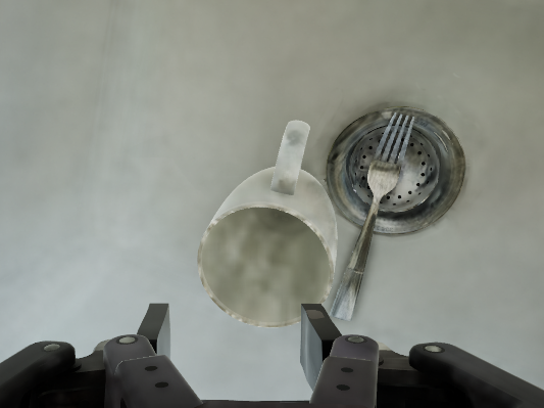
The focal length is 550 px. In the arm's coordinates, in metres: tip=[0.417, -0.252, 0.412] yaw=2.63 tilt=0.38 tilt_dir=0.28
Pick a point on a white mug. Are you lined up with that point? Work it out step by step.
White mug: at (255, 226)
Going straight down, the gripper lands at: (322, 124)
Gap right in the image ≈ -0.051 m
Gap up in the image ≈ -0.092 m
Image right, in the arm's axes = (cos(yaw), sin(yaw)) = (cos(2.63), sin(2.63)) = (-0.872, 0.490)
Image up, in the arm's axes = (-sin(yaw), cos(yaw)) = (-0.490, -0.872)
Move = gap right · image right + gap up · image up = -0.051 · (-0.872, 0.490) + (-0.092) · (-0.490, -0.872) = (0.090, 0.055) m
New position = tip + move = (0.417, -0.252) + (0.090, 0.055) = (0.507, -0.197) m
Length of the move = √(0.090² + 0.055²) = 0.105 m
Lined up (within 0.02 m)? 0.105 ≥ 0.02, so no
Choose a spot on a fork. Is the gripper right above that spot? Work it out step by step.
Fork: at (379, 185)
Going straight down, the gripper lands at: (322, 124)
Gap right in the image ≈ 0.053 m
Gap up in the image ≈ -0.055 m
Image right, in the arm's axes = (cos(yaw), sin(yaw)) = (cos(2.63), sin(2.63)) = (-0.872, 0.490)
Image up, in the arm's axes = (-sin(yaw), cos(yaw)) = (-0.490, -0.872)
Move = gap right · image right + gap up · image up = 0.053 · (-0.872, 0.490) + (-0.055) · (-0.490, -0.872) = (-0.019, 0.074) m
New position = tip + move = (0.417, -0.252) + (-0.019, 0.074) = (0.398, -0.178) m
Length of the move = √((-0.019)² + 0.074²) = 0.076 m
Lined up (within 0.02 m)? 0.076 ≥ 0.02, so no
